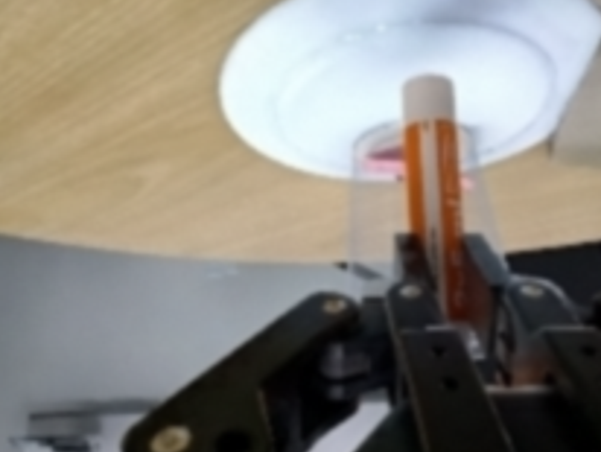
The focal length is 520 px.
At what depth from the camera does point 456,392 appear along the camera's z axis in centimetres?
8.5

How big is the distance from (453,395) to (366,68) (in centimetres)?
16.4

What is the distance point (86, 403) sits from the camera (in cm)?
166.5

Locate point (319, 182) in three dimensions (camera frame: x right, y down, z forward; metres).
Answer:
(0.015, -0.033, 0.360)

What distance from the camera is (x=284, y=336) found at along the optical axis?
0.359ft

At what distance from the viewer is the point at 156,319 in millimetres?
1640

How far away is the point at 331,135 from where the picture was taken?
0.899 ft

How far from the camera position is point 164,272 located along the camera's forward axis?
1.68m

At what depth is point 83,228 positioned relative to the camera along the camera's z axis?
44.9cm

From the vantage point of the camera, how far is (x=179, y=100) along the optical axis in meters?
0.26

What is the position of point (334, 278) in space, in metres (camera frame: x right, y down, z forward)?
(0.096, 0.129, 1.417)

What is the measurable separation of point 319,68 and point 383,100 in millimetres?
39

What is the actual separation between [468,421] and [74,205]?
37.4 cm

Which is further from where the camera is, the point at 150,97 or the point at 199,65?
the point at 150,97

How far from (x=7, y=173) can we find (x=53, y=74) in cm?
13.1

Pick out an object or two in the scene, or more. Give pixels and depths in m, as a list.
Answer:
- orange marker (436, 161): 0.164 m
- white plate (345, 45): 0.206 m
